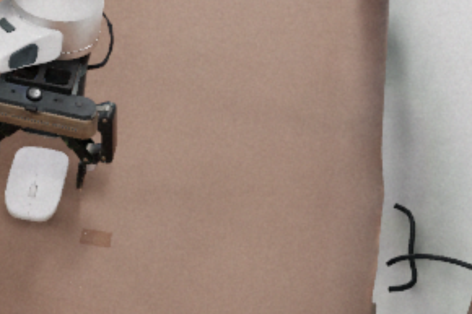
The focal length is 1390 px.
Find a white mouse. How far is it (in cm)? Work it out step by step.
Location: (34, 184)
Endpoints: (8, 177), (61, 190)
Size in the image = √((61 − 8)² + (190 − 177)²) = 55 px
Physical size ≈ 5.7 cm
Distance from the camera = focal length × physical size ÷ size in the image = 1390 × 5.7 ÷ 55 = 144.1 cm
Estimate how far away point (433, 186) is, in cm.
154.6
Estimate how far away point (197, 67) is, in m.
1.683
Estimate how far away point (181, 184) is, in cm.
149.0
